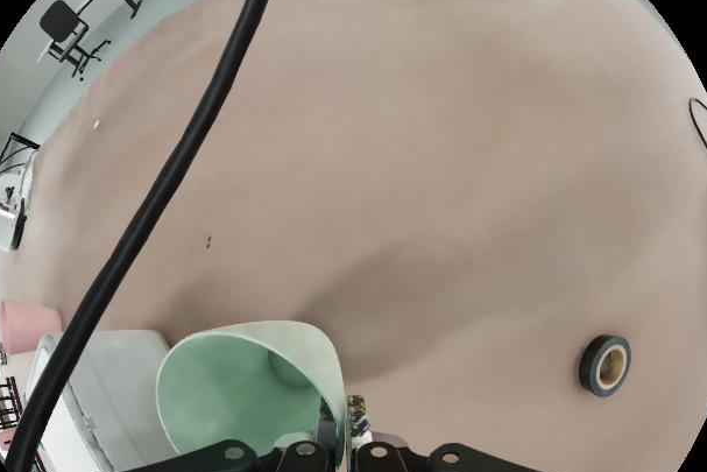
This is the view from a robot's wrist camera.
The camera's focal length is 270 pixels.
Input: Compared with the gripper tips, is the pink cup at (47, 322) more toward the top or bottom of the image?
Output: Top
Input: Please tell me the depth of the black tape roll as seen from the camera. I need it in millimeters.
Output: 133mm
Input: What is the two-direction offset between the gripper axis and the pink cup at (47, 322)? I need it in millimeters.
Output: Left by 431mm, down by 27mm
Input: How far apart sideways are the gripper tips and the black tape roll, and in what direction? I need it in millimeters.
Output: Right by 216mm
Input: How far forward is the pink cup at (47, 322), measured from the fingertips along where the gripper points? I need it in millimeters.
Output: 122mm
